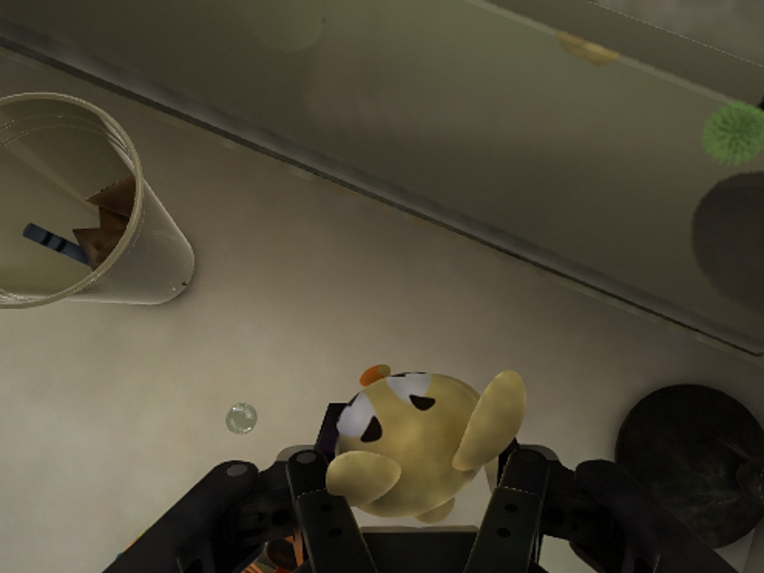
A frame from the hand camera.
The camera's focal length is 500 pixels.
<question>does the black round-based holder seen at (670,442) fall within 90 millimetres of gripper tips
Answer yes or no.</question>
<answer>no</answer>
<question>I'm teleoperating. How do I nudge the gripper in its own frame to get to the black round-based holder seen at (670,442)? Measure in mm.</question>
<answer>Move the gripper 147 millimetres right, 57 millimetres down and 81 millimetres forward.</answer>
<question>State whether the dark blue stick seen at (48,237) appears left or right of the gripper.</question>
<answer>Confirmed: left.</answer>
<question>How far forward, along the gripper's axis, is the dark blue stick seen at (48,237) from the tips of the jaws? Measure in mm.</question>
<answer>About 78 millimetres, forward only.</answer>
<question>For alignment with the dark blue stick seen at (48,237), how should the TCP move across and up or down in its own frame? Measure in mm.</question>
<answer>The in-plane displacement from the gripper axis to the dark blue stick seen at (48,237) amounts to 186 millimetres left and 62 millimetres up.</answer>
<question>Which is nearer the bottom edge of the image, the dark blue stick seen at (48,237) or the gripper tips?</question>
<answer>The gripper tips are nearer the bottom of the image than the dark blue stick seen at (48,237).</answer>
